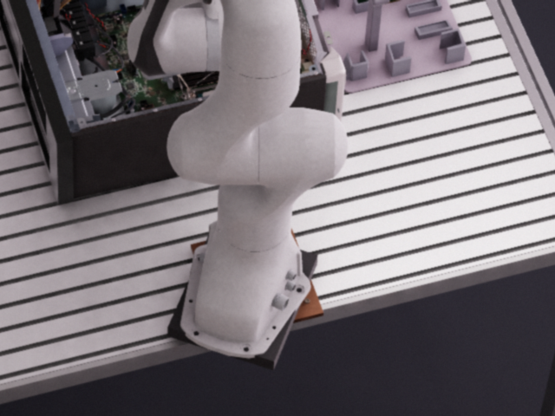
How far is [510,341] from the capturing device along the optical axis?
4.91 metres

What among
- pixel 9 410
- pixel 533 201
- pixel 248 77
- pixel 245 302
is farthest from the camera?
pixel 9 410

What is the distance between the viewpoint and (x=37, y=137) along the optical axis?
4.15 meters

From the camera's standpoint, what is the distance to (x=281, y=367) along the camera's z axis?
4.86 meters

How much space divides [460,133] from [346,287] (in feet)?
1.16

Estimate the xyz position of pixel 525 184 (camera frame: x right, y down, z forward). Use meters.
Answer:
(0.394, -0.038, 4.157)

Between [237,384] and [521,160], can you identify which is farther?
[237,384]

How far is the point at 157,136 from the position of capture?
403.3 cm

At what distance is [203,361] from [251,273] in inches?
39.57

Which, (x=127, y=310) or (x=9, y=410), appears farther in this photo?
(x=9, y=410)

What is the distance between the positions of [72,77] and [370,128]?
489 millimetres

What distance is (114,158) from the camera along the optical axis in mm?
4048

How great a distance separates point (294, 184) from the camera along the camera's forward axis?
12.199 feet

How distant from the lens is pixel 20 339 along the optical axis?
13.009ft

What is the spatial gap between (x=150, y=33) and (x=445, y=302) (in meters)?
1.31

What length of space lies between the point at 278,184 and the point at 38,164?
0.58 m

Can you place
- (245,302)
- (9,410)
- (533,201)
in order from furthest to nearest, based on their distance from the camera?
1. (9,410)
2. (533,201)
3. (245,302)

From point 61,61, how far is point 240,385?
94.6 centimetres

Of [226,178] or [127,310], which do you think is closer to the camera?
[226,178]

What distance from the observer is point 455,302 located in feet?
16.26

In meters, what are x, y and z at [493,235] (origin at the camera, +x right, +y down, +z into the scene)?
(0.339, 0.043, 4.100)

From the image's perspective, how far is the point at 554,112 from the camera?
423.7cm

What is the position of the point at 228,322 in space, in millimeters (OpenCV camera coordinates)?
(-73, 171, 3899)
